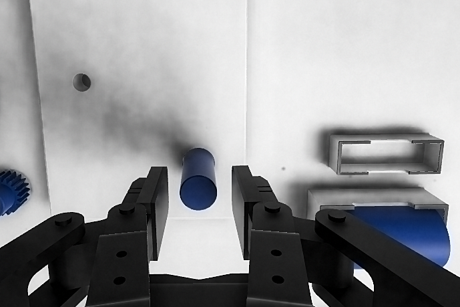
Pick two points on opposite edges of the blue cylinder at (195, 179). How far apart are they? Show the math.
True size ≈ 1.5 cm
Edges: (181, 179), (215, 179)
Size in the image = 215 - 181 = 34 px
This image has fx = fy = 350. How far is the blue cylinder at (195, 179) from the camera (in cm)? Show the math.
Depth = focal length · true size / size in the image = 350 · 1.5 / 34 = 15.4 cm
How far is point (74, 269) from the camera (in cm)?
10.3
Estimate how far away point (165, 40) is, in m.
0.17
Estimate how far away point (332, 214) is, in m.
0.10
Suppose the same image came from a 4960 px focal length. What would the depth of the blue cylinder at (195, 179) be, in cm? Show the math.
Depth = focal length · true size / size in the image = 4960 · 1.5 / 34 = 218.8 cm
